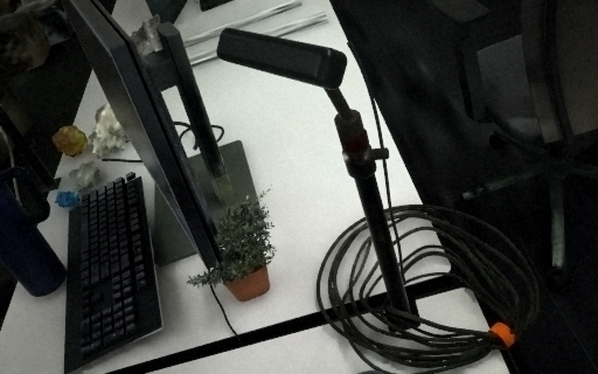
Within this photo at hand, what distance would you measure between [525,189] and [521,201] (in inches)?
2.29

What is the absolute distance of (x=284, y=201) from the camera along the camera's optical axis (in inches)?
44.97

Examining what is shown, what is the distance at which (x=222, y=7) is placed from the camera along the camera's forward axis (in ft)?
6.46

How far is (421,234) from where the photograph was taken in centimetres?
98.7

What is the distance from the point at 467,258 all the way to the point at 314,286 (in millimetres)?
1063

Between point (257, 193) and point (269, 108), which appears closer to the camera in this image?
point (257, 193)

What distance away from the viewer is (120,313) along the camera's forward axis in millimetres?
989

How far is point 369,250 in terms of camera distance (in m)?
0.98

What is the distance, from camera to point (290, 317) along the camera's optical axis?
929mm

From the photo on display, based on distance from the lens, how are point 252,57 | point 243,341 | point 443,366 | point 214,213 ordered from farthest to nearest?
point 214,213 → point 243,341 → point 443,366 → point 252,57

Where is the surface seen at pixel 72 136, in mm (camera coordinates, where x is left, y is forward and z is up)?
(527, 1434, 118)

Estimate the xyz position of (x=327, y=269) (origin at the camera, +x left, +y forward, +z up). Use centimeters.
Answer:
(-4.6, 98.3, -13.2)

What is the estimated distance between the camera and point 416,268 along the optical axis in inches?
36.85

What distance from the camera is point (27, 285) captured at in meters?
1.09

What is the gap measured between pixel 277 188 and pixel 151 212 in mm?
263

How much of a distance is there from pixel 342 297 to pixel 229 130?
60.1cm

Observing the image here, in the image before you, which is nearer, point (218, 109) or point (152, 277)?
point (152, 277)
